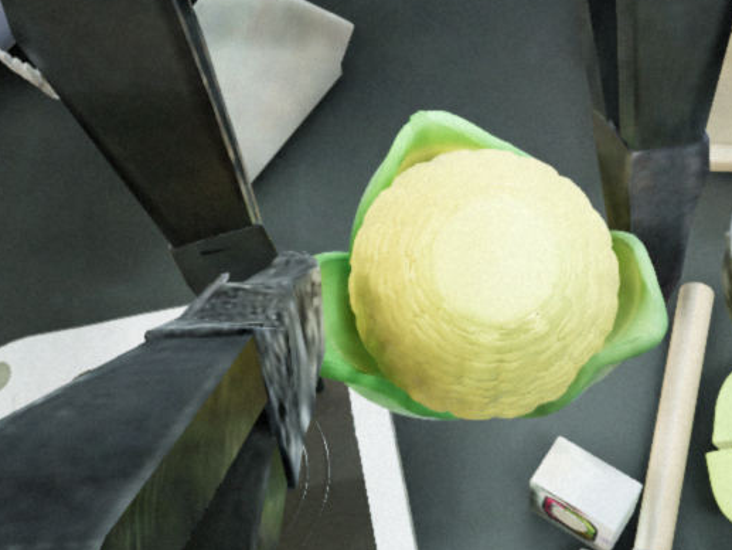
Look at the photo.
> So how far away from us is the white sushi slice @ (585, 503) in this picture? [centimetres]
41.5 cm
> From the camera, how far is the spot at (561, 128)? [centimetres]
54.3 cm
> Which of the spot at (712, 54) or the spot at (555, 421) is the shorter distance from the camera?
the spot at (712, 54)
> What's the camera's distance to the spot at (99, 329)? [centimetres]
47.7 cm
> Measure the straight-line distance from the white sushi slice @ (585, 503) to the spot at (712, 54). [centimetres]
28.0 cm
